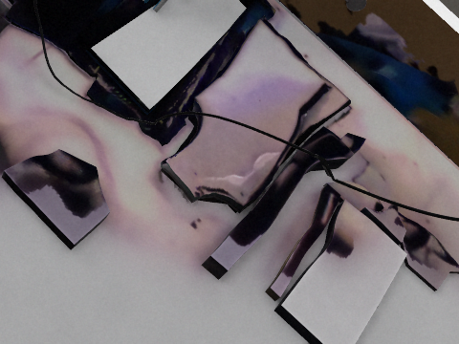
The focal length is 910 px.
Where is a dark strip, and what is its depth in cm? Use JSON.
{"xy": [300, 162], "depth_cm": 263.9}
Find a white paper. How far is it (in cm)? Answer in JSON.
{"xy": [183, 24], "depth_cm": 272.4}
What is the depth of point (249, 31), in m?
2.815
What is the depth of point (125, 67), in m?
2.585
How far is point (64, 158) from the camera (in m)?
2.404
